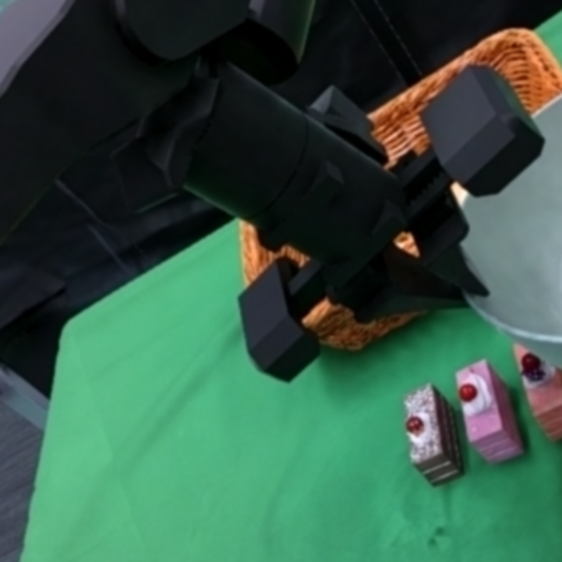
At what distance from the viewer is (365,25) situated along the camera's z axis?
4.019 feet

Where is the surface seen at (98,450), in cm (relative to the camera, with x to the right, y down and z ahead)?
(-17.9, 16.7, 91.4)

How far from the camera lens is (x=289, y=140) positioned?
1.342 feet

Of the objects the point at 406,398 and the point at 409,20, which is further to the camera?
the point at 409,20

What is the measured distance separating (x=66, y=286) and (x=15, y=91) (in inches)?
45.30

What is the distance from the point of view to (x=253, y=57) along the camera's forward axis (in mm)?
425

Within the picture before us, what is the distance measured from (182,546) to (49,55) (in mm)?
515

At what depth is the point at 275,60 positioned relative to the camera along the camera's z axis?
436 millimetres

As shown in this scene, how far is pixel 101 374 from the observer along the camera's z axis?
100.4cm

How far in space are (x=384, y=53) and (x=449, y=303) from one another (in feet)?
2.680

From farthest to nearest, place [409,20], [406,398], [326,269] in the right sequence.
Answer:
[409,20], [406,398], [326,269]

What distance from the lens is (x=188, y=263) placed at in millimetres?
1044

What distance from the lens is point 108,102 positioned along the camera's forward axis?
342mm

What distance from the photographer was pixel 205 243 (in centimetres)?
104.9

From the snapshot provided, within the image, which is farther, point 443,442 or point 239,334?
point 239,334

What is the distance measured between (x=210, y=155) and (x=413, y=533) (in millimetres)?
338

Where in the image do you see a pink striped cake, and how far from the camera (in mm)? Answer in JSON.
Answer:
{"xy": [479, 383], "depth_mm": 616}

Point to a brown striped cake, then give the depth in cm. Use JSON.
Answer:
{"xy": [438, 428], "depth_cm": 62.1}

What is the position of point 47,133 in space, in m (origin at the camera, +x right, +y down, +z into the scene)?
(-0.081, -0.051, 0.331)
